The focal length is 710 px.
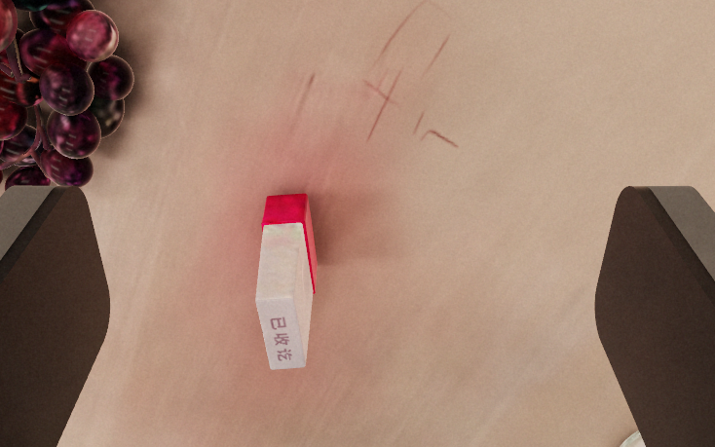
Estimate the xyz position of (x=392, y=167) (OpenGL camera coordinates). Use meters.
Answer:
(0.014, 0.023, -0.290)

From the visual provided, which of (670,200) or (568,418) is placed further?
(568,418)

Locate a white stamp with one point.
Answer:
(290,324)

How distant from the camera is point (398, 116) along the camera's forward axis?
277 millimetres

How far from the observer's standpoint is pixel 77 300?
3.22 inches

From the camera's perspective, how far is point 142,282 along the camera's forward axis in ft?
1.05

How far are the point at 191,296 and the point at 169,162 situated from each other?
2.75 inches

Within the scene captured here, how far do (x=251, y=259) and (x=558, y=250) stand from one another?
13.5 cm

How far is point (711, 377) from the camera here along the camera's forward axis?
0.204 feet

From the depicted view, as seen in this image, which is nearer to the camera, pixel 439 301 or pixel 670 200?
pixel 670 200

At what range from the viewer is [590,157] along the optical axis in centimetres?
28.8

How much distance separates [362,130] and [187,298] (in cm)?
11.6

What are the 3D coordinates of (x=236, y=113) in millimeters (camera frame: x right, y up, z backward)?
(-47, 43, -276)

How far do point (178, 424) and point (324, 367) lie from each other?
3.44 inches

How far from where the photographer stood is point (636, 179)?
29.4cm

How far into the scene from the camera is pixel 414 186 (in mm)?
295

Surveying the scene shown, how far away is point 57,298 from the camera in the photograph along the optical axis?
7.7cm
